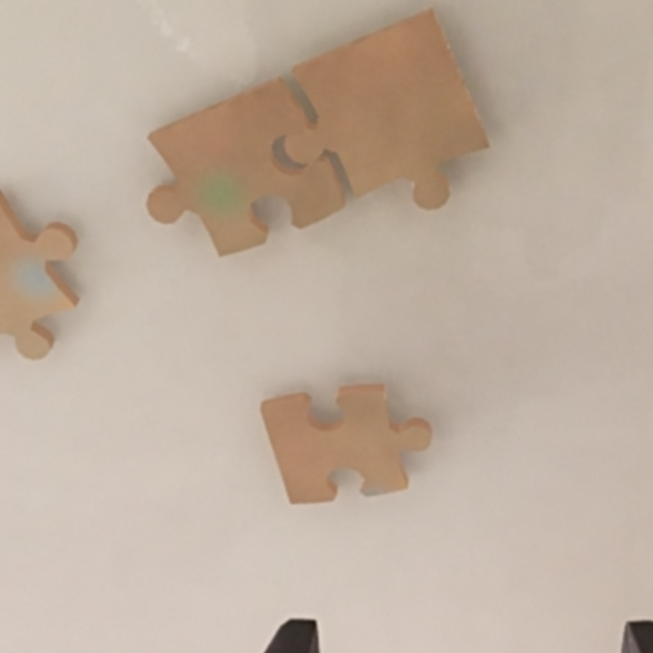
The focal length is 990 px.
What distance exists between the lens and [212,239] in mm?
124

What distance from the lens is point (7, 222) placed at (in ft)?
0.411

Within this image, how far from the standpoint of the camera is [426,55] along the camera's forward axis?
0.109m

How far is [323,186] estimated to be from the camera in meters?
0.119

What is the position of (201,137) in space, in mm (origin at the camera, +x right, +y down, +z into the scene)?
(-15, -22, 117)

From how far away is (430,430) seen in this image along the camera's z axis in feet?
0.453

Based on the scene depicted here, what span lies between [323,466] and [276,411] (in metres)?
0.011

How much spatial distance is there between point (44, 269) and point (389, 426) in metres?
0.050

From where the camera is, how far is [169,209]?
0.122m

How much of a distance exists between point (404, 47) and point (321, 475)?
2.49 inches

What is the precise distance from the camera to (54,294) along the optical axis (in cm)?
13.0

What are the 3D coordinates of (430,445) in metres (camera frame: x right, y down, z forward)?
(0.014, 0.016, 0.138)

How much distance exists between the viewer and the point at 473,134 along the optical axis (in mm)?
113

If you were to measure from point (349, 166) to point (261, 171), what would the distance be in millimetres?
11

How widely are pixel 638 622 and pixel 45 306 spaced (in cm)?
8.2

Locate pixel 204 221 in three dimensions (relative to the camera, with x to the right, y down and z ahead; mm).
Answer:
(-15, -13, 123)

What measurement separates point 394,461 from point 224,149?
0.051 meters

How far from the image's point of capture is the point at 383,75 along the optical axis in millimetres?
110
